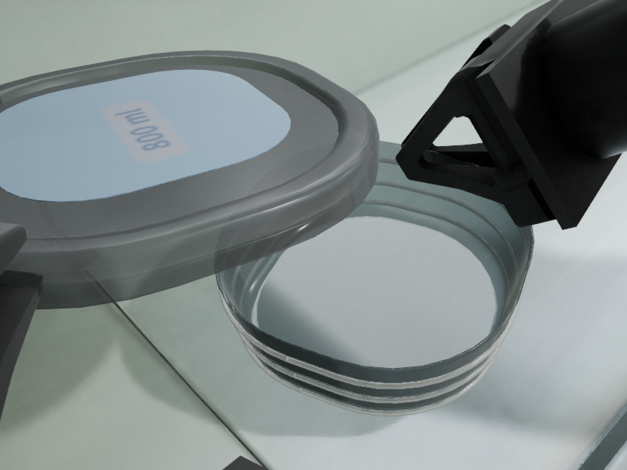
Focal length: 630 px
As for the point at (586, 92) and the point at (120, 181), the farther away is the point at (586, 92).
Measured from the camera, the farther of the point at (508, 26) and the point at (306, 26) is the point at (306, 26).
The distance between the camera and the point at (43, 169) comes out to 184 millimeters.
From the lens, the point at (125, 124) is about 208 millimeters away.
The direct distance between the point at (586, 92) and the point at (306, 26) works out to 258 millimeters.
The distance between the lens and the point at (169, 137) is 198 millimeters.
